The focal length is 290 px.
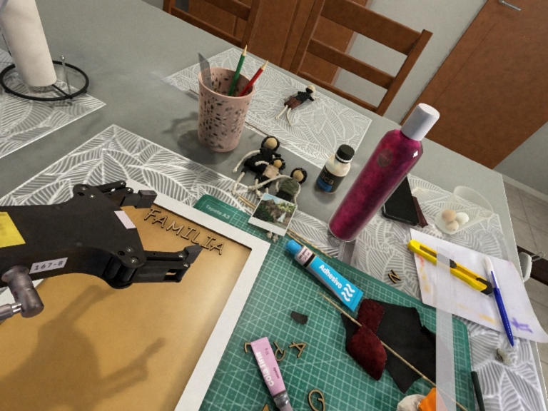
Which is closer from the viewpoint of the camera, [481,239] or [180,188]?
[180,188]

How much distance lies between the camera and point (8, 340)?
27.9cm

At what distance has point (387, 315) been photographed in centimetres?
41.0

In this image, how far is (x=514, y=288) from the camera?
515 mm

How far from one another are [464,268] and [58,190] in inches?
25.64

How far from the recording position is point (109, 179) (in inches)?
17.14

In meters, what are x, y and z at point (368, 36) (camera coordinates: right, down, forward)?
(0.313, -0.561, 0.953)

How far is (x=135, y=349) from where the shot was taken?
30.2cm

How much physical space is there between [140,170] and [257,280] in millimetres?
257

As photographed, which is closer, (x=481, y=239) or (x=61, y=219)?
(x=61, y=219)

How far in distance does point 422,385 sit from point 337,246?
21.1cm

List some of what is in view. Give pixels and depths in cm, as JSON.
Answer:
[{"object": "short clear ruler", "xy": [203, 67], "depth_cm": 43.5}, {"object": "pink perforated cup", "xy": [227, 112], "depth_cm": 46.9}, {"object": "long translucent ruler", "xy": [444, 337], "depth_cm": 39.4}, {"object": "blue glue tube", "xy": [327, 272], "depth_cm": 41.2}, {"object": "black fabric scrap", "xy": [413, 349], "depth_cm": 38.8}, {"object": "magenta bottle", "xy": [367, 198], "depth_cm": 40.9}]

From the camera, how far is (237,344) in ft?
1.105

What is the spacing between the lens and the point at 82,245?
0.186m

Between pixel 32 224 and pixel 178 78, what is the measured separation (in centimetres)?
57.4

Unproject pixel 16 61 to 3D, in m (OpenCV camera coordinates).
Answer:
(-0.413, -0.231, 0.462)

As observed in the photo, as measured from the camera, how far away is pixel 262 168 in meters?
0.525

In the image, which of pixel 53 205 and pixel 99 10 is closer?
pixel 53 205
